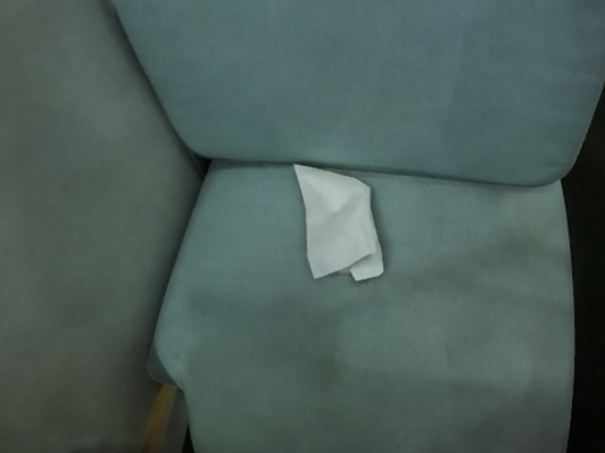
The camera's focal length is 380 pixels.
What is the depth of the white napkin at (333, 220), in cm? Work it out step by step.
Physical size ≈ 9.2 cm
Endpoints: (307, 224), (371, 215)
Size in pixels = sqrt((371 - 307)^2 + (224 - 215)^2) = 65 px
Depth = focal length * physical size / size in pixels = 380 * 9.2 / 65 = 53.8 cm
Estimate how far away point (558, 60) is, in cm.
31.2
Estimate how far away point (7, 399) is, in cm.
31.0
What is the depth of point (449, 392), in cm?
40.7
